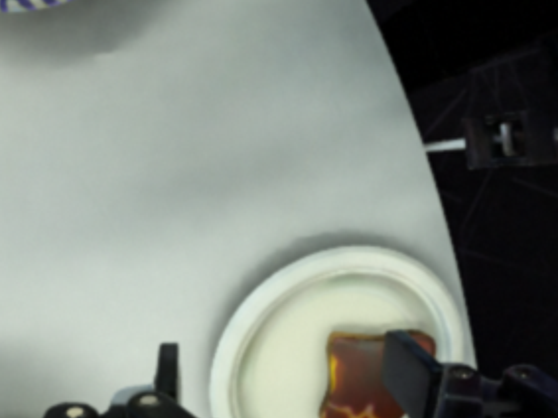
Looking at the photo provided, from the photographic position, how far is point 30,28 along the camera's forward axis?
0.21 meters

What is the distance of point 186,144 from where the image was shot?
0.760 ft

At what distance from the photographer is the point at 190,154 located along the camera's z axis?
0.762 ft

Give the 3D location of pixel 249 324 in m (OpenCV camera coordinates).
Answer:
(-0.014, 0.057, 0.223)

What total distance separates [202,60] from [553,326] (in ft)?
4.42

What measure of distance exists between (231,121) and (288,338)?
12.0 centimetres

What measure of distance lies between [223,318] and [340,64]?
152 mm

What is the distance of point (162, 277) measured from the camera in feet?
0.76

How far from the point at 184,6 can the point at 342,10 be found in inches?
3.44

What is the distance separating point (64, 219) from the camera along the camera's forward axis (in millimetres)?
222

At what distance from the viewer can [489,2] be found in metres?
0.28

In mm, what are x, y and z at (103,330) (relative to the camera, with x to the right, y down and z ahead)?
(-94, 66, 228)

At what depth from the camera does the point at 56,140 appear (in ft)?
0.72

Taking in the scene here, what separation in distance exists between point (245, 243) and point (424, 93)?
0.95m

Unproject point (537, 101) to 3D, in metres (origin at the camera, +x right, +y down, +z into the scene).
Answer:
(0.725, -0.300, 1.123)

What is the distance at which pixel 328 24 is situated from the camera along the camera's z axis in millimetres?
242

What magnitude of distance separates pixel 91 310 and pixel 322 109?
0.541 ft

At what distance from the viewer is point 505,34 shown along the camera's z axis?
276mm
